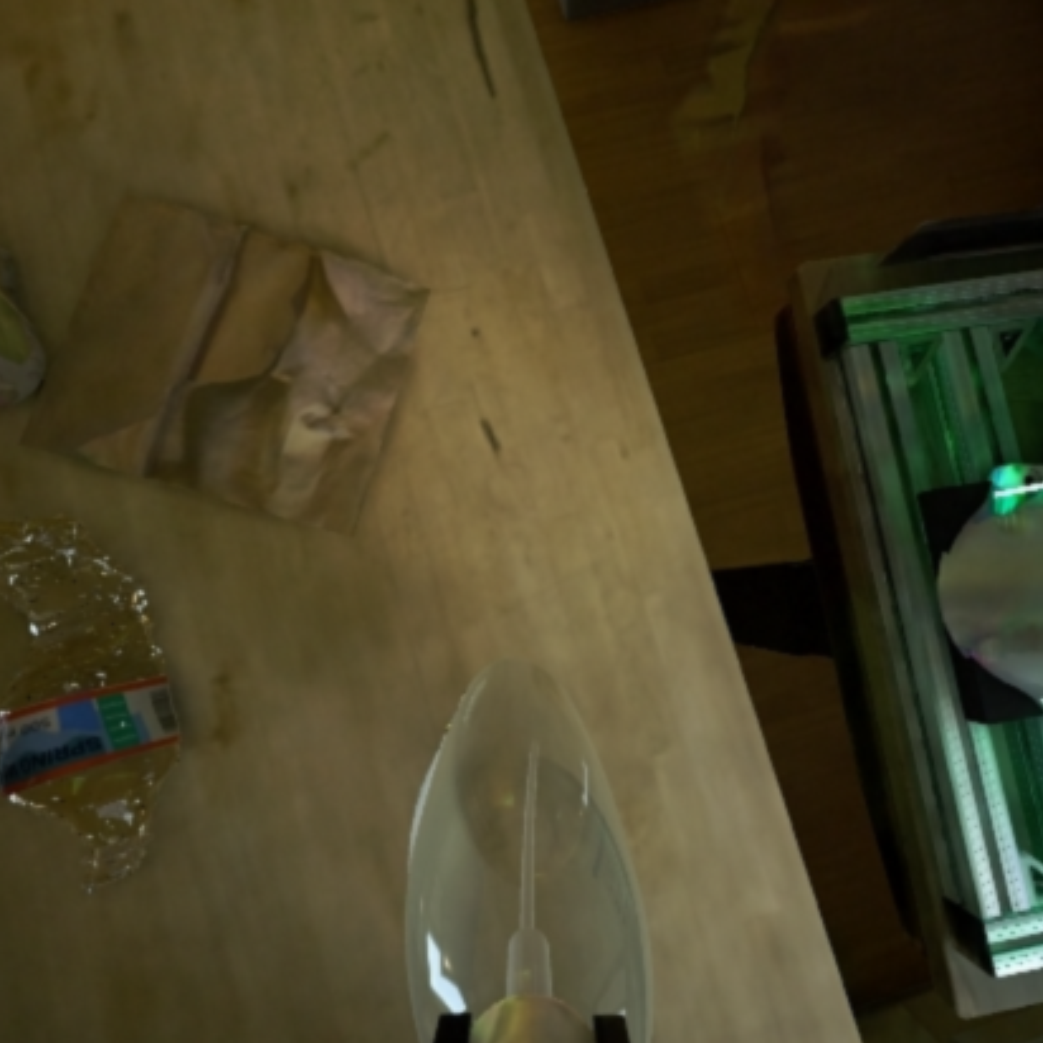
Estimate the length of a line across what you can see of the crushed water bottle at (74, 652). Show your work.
Physical size: about 18.4 cm
Endpoints: (57, 516), (103, 882)
Size in pixels = sqrt((103 - 57)^2 + (882 - 516)^2) = 369 px
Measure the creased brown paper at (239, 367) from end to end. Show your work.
Physical size: about 20.1 cm
Endpoints: (71, 317), (391, 412)
Size in pixels = sqrt((391 - 71)^2 + (412 - 317)^2) = 334 px
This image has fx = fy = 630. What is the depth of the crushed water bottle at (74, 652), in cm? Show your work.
Depth = focal length * physical size / size in pixels = 630 * 18.4 / 369 = 31.4 cm
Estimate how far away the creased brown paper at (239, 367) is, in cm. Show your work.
Depth = focal length * physical size / size in pixels = 630 * 20.1 / 334 = 37.9 cm
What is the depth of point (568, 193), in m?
0.406
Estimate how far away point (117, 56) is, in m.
0.403
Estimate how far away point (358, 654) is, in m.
0.368
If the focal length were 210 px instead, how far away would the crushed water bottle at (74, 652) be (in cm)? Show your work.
Depth = focal length * physical size / size in pixels = 210 * 18.4 / 369 = 10.5 cm
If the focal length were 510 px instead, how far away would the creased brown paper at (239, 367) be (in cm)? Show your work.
Depth = focal length * physical size / size in pixels = 510 * 20.1 / 334 = 30.7 cm
